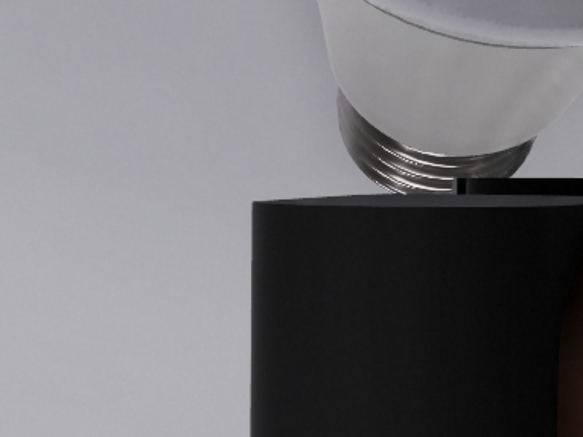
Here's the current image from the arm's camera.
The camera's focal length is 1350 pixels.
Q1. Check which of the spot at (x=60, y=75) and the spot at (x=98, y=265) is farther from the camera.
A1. spot at (x=98, y=265)

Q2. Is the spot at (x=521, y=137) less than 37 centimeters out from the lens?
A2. Yes.

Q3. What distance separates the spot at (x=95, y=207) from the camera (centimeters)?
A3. 21.8

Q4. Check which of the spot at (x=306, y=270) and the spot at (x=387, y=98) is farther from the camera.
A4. spot at (x=387, y=98)

